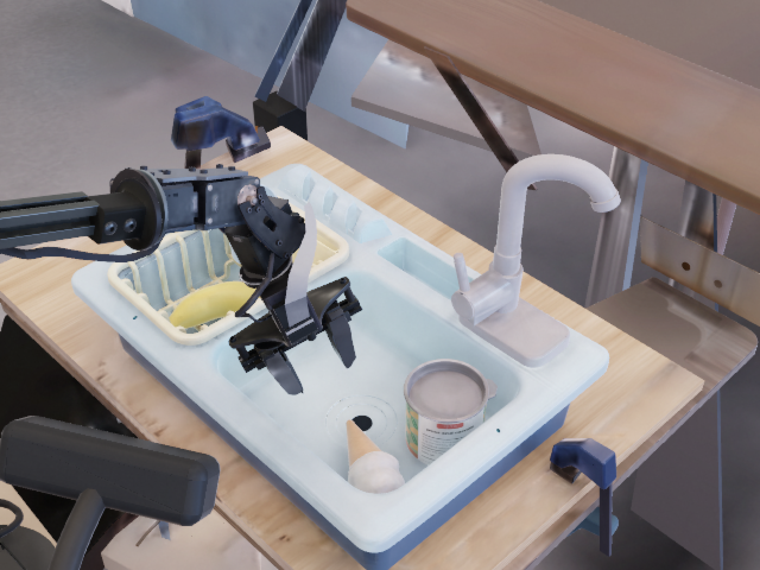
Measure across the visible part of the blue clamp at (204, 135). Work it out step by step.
Physical size ≈ 8.7 cm
Edges: (175, 147), (246, 118)
Size in pixels = √((246 − 175)² + (147 − 118)²) = 77 px
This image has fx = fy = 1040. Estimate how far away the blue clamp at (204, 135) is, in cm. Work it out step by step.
Depth = focal length × physical size / size in pixels = 1040 × 8.7 / 77 = 117.5 cm
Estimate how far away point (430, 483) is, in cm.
73.8
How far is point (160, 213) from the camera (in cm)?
62.5
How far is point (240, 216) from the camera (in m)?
0.688
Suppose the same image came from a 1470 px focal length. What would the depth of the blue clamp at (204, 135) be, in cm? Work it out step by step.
Depth = focal length × physical size / size in pixels = 1470 × 8.7 / 77 = 166.1 cm
